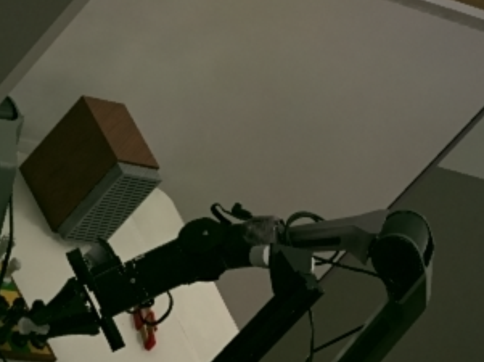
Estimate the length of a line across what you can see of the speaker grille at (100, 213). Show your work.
True span ~ 14.6 cm
Edge pixels: (75, 242), (143, 167)
Span in pixels = sqrt((143 - 75)**2 + (242 - 167)**2) = 101 px
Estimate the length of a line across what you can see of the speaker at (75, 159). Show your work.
True span ~ 17.4 cm
Edge pixels: (29, 189), (135, 123)
Span in pixels = sqrt((135 - 29)**2 + (189 - 123)**2) = 125 px
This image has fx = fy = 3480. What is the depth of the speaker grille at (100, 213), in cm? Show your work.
Distance from the camera = focal length * true span / span in pixels = 3480 * 14.6 / 101 = 503.0 cm
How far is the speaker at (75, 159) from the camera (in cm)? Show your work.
Distance from the camera = focal length * true span / span in pixels = 3480 * 17.4 / 125 = 484.4 cm
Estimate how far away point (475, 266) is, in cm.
575.7
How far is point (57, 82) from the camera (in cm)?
485.3
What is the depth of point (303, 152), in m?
5.208
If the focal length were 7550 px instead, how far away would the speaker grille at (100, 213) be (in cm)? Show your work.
Distance from the camera = focal length * true span / span in pixels = 7550 * 14.6 / 101 = 1091.4 cm
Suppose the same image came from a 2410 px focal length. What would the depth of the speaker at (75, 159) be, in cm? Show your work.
Distance from the camera = focal length * true span / span in pixels = 2410 * 17.4 / 125 = 335.5 cm
